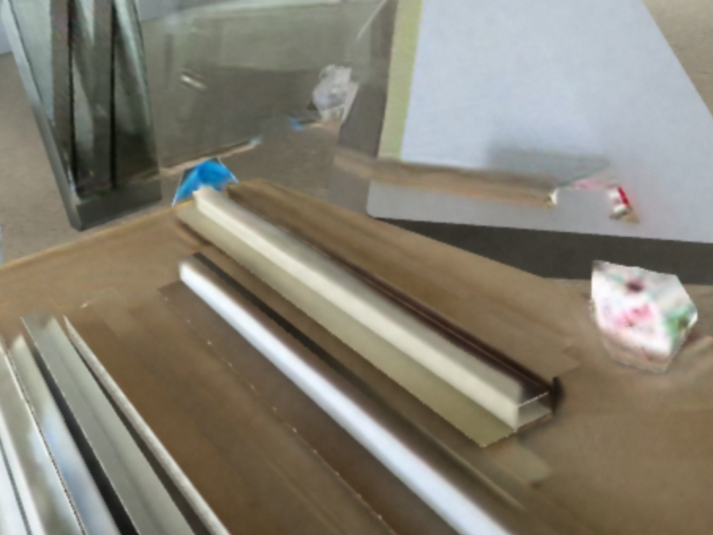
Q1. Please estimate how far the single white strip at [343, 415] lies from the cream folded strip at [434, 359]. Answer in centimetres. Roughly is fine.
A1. approx 7 cm

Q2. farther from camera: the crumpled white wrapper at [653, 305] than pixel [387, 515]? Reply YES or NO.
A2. YES

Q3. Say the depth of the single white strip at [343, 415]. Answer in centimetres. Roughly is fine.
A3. Somewhere near 45 cm.

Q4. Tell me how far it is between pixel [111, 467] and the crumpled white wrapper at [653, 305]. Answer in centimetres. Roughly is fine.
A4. Estimated: 33 cm.

